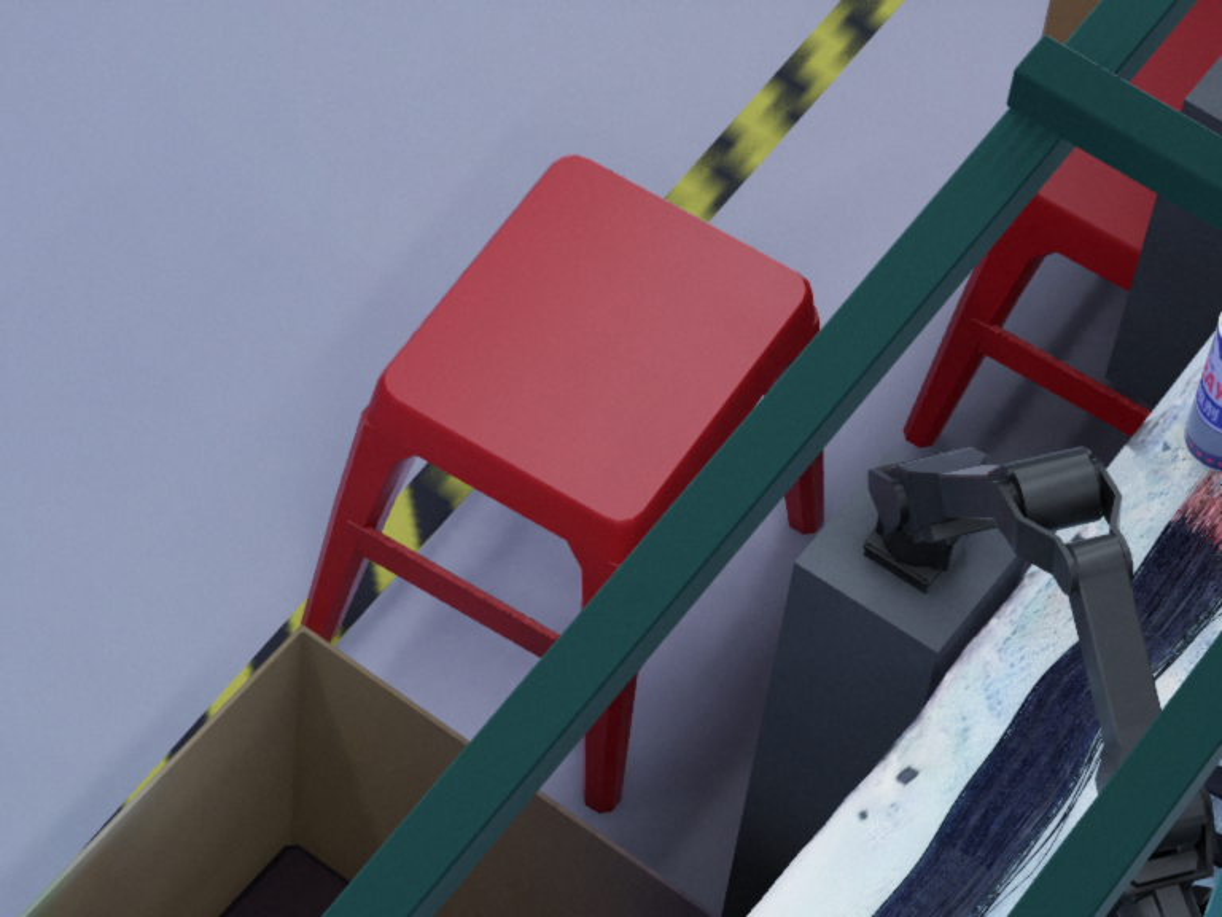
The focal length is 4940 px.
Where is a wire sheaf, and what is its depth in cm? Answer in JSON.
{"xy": [1039, 799], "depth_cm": 388.5}
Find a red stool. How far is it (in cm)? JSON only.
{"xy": [573, 322], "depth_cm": 452.6}
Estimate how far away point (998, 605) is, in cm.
407.6
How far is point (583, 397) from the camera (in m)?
4.48
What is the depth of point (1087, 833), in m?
2.55
